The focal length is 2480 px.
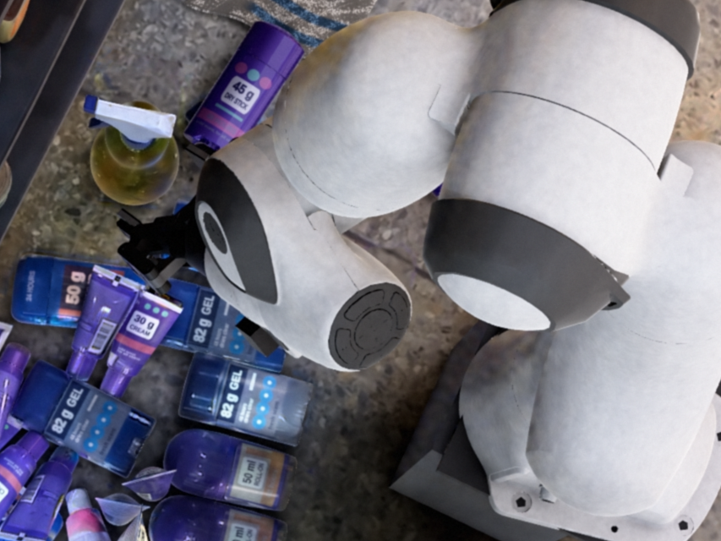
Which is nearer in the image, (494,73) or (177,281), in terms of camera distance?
(494,73)

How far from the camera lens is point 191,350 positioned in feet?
7.25

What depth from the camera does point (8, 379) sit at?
2169mm

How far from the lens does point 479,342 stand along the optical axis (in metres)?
2.02

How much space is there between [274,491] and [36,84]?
1.406 feet

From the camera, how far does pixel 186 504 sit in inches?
85.23

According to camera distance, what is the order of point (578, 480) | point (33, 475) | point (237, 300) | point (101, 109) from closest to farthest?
1. point (578, 480)
2. point (237, 300)
3. point (101, 109)
4. point (33, 475)

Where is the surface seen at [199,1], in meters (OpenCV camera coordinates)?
(-0.148, -0.248, 2.286)

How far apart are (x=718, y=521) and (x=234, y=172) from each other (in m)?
0.76

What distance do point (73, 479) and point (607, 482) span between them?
717 mm

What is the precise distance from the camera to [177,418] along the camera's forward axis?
2216mm

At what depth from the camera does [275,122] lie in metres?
1.50

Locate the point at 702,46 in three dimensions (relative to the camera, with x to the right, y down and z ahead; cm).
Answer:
(32.2, -21.1, 233.7)

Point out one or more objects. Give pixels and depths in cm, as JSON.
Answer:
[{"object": "purple tube", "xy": [142, 330], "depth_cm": 218.6}, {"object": "dark blue gel stick", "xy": [84, 418], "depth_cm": 217.9}]

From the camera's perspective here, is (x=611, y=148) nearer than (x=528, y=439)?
Yes

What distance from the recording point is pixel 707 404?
5.272 ft

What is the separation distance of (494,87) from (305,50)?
94.4 cm

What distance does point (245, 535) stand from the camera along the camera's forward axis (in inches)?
85.21
